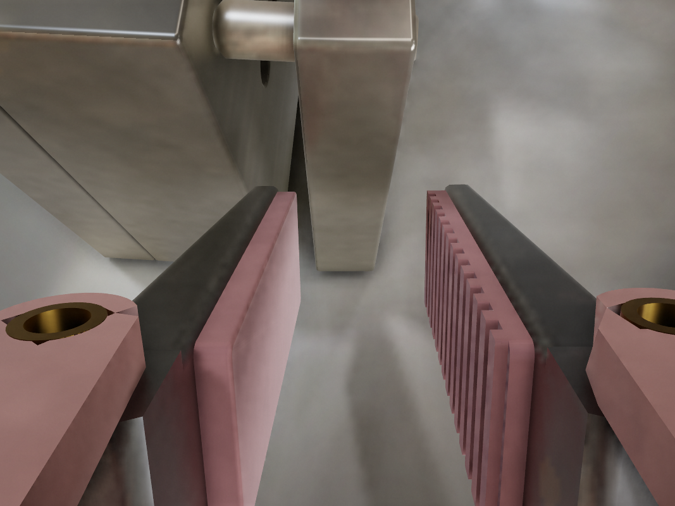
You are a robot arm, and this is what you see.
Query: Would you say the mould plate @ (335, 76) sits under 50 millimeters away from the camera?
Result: No.
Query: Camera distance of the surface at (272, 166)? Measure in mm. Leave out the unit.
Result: 143
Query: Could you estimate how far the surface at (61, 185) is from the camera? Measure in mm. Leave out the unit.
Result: 121
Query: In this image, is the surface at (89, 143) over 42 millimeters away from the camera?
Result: Yes.
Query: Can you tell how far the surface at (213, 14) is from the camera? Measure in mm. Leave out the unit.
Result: 89
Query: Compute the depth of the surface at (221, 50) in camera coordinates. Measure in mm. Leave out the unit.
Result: 90
